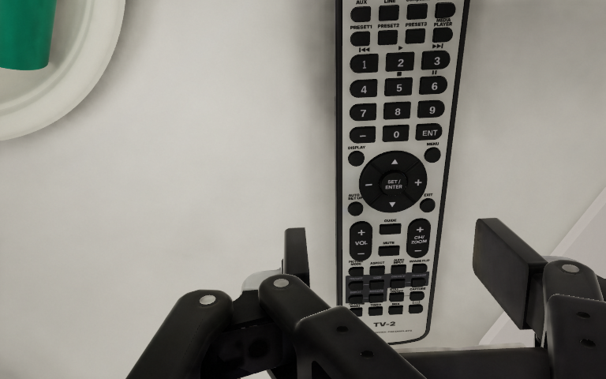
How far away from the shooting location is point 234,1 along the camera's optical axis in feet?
0.617

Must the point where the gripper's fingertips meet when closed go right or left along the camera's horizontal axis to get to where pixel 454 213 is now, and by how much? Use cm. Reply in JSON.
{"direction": "right", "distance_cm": 4.7}

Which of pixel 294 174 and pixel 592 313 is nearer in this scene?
pixel 592 313

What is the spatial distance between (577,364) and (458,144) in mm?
151

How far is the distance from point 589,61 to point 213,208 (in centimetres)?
18.6

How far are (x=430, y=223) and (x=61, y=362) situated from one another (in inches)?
9.17

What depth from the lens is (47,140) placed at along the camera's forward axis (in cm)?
21.4

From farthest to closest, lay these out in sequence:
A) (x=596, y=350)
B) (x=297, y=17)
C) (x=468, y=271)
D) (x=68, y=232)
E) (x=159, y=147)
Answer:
(x=468, y=271) > (x=68, y=232) > (x=159, y=147) > (x=297, y=17) > (x=596, y=350)

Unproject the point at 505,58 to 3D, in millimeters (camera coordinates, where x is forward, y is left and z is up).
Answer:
(203, -88, 57)

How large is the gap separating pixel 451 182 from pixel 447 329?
0.330 feet

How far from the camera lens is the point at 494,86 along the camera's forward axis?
8.21 inches

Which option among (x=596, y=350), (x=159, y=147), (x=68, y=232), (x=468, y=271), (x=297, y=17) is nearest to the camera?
(x=596, y=350)

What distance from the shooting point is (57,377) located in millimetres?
287

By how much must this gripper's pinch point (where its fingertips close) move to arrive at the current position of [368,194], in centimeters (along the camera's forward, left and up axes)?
(3.4, 0.2, 1.6)

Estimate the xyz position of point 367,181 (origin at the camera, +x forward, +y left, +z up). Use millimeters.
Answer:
(203, -28, 3)

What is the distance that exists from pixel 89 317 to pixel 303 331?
8.35 inches

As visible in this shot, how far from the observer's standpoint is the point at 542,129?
0.219m

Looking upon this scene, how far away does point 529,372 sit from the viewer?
0.294 ft

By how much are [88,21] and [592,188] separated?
0.244 metres

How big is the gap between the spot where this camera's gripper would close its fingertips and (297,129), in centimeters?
7.1

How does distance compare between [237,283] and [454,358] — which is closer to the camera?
[454,358]

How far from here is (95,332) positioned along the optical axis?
0.271 m

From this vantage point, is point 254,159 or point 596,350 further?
point 254,159

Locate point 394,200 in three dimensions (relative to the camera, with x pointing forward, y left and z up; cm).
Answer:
(20.8, -4.1, -0.5)

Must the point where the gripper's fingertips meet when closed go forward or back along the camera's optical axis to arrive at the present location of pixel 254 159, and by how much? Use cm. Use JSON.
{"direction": "forward", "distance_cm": 4.9}

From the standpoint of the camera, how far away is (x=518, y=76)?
207 millimetres

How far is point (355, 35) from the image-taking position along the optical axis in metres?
0.174
